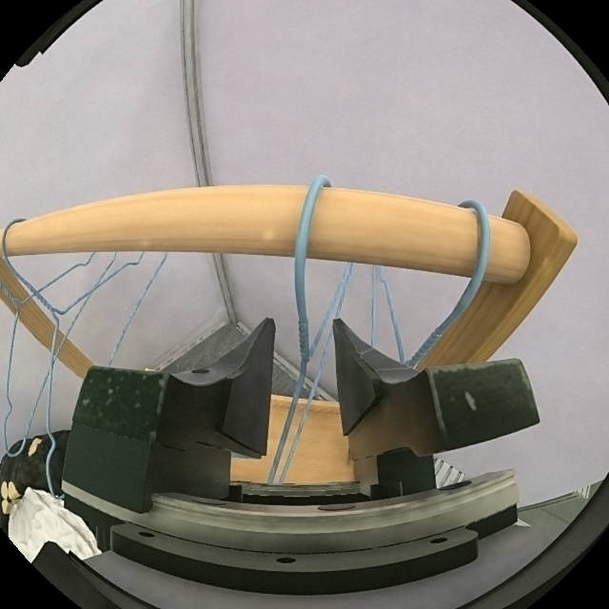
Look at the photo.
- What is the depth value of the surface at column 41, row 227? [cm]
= 10.0
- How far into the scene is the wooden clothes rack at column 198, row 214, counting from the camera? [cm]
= 8.9
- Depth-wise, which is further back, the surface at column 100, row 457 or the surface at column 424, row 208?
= surface at column 424, row 208
